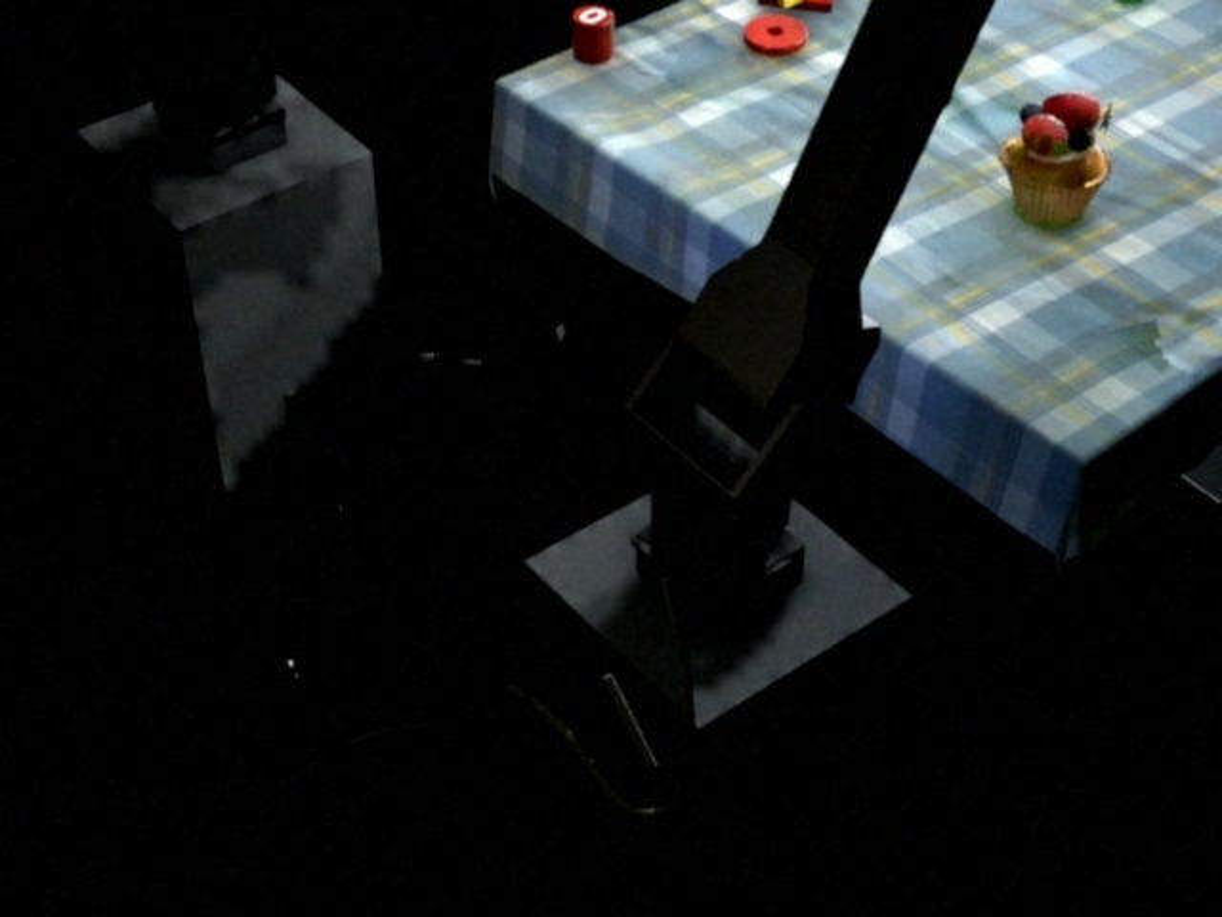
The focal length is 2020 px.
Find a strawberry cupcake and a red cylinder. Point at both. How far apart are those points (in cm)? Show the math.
Strawberry cupcake: at (1062, 190), depth ≈ 121.3 cm
Red cylinder: at (598, 25), depth ≈ 136.2 cm
Offset across the image ≈ 30.9 cm
Depth offset = 136.2 − 121.3 = 14.9 cm
Total distance = √(offset across the image² + depth offset²) = √(30.9² + 14.9²) = 34.3 cm
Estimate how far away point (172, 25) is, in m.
1.224
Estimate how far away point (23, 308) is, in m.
2.320
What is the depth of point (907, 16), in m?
0.867
